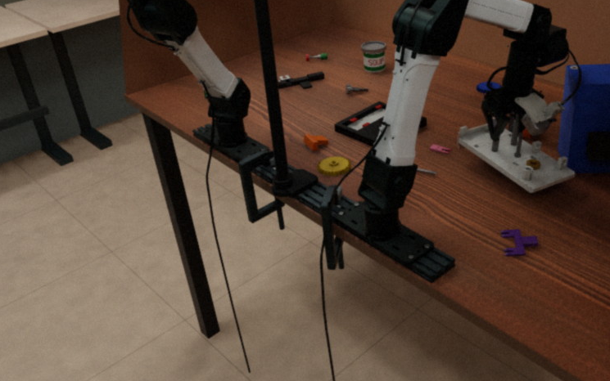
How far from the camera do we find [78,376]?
2.239 metres

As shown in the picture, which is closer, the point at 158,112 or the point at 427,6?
the point at 427,6

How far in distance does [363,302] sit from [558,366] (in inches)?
58.67

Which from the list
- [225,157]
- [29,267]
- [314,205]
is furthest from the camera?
[29,267]

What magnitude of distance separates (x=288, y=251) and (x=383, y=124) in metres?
1.664

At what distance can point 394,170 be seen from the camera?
3.433 ft

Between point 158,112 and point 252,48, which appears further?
point 252,48

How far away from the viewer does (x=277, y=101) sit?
1195 mm

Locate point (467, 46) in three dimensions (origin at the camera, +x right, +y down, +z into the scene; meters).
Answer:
(0.483, -0.429, 1.814)

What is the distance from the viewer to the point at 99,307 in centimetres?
251.9

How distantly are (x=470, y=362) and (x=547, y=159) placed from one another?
3.376 feet

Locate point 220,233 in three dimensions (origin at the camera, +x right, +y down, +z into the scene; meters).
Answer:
(-0.361, 0.184, 2.821)

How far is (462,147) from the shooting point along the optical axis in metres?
1.333

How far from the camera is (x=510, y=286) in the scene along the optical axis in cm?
101.2

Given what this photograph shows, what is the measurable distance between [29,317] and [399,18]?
6.768 ft

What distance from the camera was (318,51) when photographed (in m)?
2.000

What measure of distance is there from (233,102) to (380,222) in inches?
19.32

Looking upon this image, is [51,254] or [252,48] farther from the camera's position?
[51,254]

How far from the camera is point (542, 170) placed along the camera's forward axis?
1198 mm

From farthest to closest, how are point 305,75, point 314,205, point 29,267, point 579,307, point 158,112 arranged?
point 29,267 > point 305,75 > point 158,112 > point 314,205 > point 579,307

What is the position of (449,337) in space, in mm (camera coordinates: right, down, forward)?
(496, 502, 2149)

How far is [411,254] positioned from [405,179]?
0.427ft

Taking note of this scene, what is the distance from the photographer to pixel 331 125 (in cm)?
156.2
